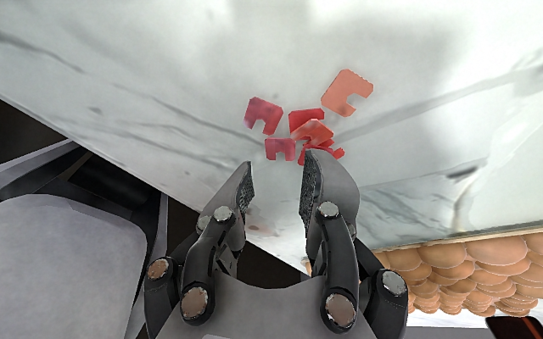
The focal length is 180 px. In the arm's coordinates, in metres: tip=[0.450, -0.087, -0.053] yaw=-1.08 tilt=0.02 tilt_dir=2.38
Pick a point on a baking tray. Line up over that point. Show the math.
Baking tray: at (467, 239)
Spot straight below the gripper: (279, 149)
Gap right in the picture ≈ 0.211 m
Gap up in the picture ≈ -0.124 m
Picture right, in the arm's axes = (cos(yaw), sin(yaw)) = (cos(-1.08), sin(-1.08)) = (0.471, -0.882)
Picture up, in the arm's axes = (-sin(yaw), cos(yaw)) = (0.882, 0.471)
Move = gap right · picture right + gap up · picture up = 0.211 · (0.471, -0.882) + (-0.124) · (0.882, 0.471) = (-0.010, -0.245) m
Target = tip + move = (0.450, -0.087) + (-0.010, -0.245) = (0.440, -0.332) m
Distance to move = √((-0.010)² + (-0.245)²) = 0.245 m
Already lined up (within 0.02 m)? 0.245 ≥ 0.02, so no
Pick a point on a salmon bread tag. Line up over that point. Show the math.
Salmon bread tag: at (344, 80)
Spot straight below the gripper: (279, 149)
Gap right in the picture ≈ 0.037 m
Gap up in the picture ≈ 0.050 m
Picture right, in the arm's axes = (cos(yaw), sin(yaw)) = (cos(-1.08), sin(-1.08)) = (0.471, -0.882)
Picture up, in the arm's axes = (-sin(yaw), cos(yaw)) = (0.882, 0.471)
Move = gap right · picture right + gap up · picture up = 0.037 · (0.471, -0.882) + 0.050 · (0.882, 0.471) = (0.062, -0.009) m
Target = tip + move = (0.450, -0.087) + (0.062, -0.009) = (0.512, -0.096) m
Distance to move = √(0.062² + (-0.009)²) = 0.063 m
Already lined up (within 0.02 m)? 0.063 ≥ 0.02, so no
